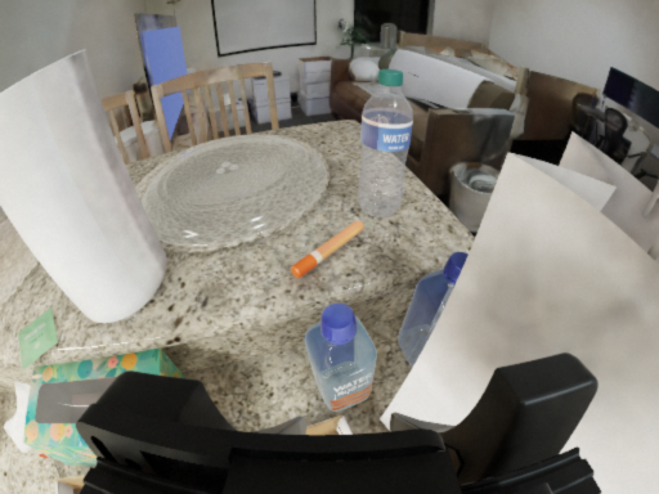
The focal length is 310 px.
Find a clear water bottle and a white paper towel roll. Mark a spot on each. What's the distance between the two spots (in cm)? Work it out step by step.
Clear water bottle: at (390, 120), depth ≈ 32.6 cm
White paper towel roll: at (59, 175), depth ≈ 18.3 cm
Offset across the image ≈ 31.0 cm
Depth offset = 32.6 − 18.3 = 14.3 cm
Distance = √(offset across the image² + depth offset²) = √(31.0² + 14.3²) = 34.1 cm
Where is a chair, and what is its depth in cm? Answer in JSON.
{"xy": [236, 71], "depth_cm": 97.8}
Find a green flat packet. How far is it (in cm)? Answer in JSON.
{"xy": [31, 337], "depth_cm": 26.3}
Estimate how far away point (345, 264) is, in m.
0.370
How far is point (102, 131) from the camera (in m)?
0.222
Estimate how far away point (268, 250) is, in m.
0.388
